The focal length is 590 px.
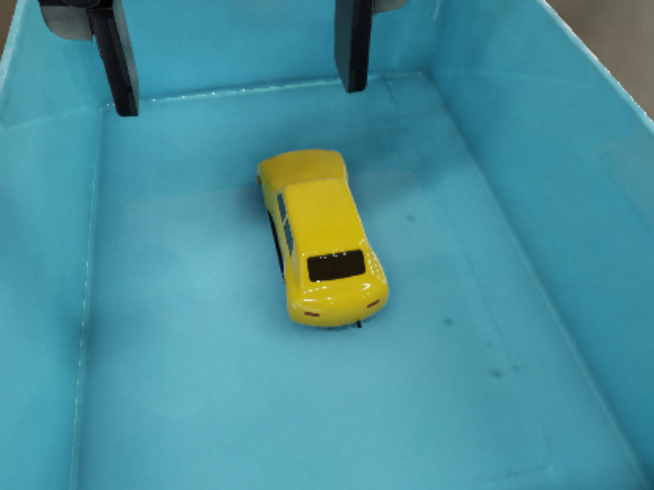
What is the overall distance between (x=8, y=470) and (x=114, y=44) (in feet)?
0.43

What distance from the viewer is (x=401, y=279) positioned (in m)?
0.29

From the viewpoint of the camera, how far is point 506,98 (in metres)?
0.31

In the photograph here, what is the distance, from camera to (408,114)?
14.79 inches

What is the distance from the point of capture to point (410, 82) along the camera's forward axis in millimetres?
397

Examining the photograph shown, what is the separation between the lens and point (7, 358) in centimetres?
19.0

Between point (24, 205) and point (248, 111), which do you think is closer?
point (24, 205)

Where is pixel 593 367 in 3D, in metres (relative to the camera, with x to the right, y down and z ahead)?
(0.114, 0.052, 0.262)

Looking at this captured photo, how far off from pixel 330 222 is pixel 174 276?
0.272ft

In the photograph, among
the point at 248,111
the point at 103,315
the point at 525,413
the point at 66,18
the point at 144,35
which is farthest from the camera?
the point at 248,111

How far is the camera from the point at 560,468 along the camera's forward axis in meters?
0.24

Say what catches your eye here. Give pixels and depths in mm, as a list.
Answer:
- yellow toy car (328, 259): 262 mm

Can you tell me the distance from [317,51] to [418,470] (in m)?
0.26

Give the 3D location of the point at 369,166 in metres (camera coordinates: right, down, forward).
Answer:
(0.025, -0.046, 0.344)

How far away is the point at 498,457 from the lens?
0.24m

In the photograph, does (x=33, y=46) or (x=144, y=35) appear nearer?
(x=33, y=46)

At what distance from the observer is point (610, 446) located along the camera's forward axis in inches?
9.63

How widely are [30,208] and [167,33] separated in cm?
16.5
